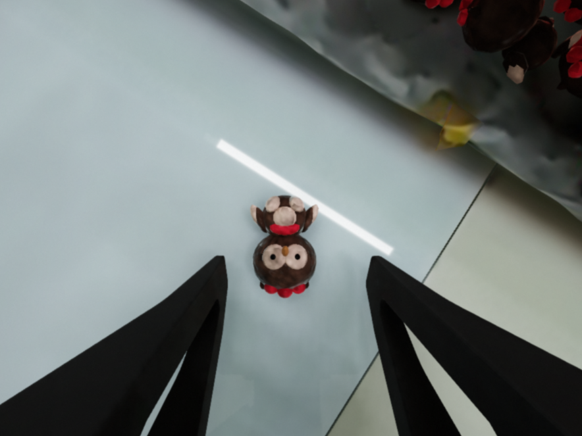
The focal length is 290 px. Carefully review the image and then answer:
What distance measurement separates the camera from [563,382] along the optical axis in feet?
0.14

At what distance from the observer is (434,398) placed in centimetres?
7.9

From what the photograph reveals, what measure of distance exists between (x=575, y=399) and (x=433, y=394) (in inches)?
1.76

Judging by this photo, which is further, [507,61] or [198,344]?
[507,61]

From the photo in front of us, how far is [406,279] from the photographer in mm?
80

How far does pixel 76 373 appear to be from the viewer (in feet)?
0.14

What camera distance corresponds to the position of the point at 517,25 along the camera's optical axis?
0.314 feet

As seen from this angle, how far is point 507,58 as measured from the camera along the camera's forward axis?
10.7cm

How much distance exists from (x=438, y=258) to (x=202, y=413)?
10.4 cm

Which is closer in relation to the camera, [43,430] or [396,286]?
[43,430]

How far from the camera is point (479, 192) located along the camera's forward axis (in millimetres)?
126

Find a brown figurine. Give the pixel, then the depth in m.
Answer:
(288, 252), 0.098 m

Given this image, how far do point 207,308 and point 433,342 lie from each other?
55 mm

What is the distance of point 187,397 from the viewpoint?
76 millimetres

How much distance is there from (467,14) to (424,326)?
10.7cm

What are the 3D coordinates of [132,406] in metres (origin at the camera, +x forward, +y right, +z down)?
(0.041, -0.023, 0.028)

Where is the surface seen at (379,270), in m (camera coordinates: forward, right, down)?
(0.092, 0.028, 0.017)

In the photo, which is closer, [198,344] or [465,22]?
[198,344]
